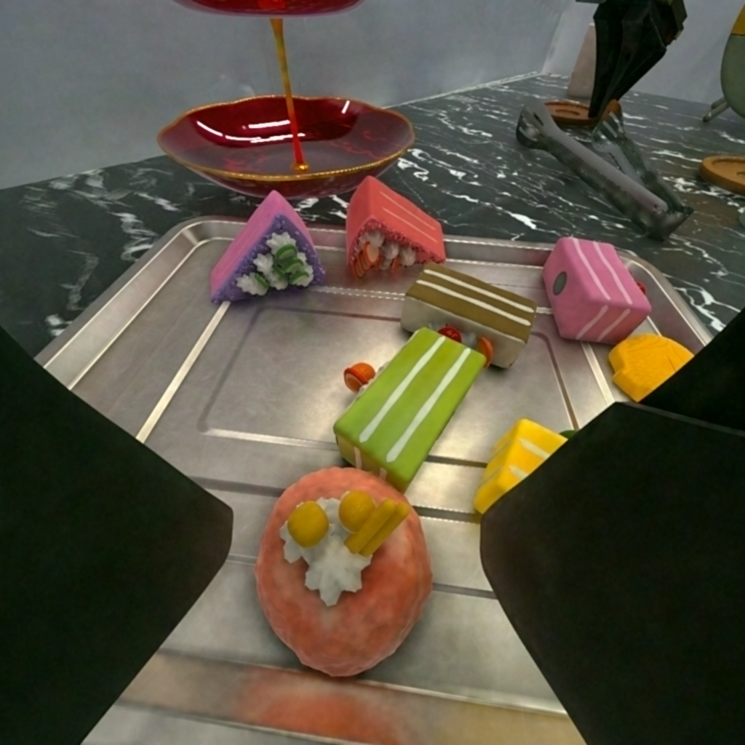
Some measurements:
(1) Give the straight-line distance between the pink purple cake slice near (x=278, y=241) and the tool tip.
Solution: Approx. 0.141 m
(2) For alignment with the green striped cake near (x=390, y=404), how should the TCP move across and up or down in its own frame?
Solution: Right by 0.009 m; up by 0.024 m
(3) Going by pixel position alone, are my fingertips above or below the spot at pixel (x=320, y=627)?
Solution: Above
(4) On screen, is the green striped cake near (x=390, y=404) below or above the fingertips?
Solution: Above
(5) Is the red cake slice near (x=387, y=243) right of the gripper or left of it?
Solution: Right
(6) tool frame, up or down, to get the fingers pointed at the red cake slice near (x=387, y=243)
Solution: Up
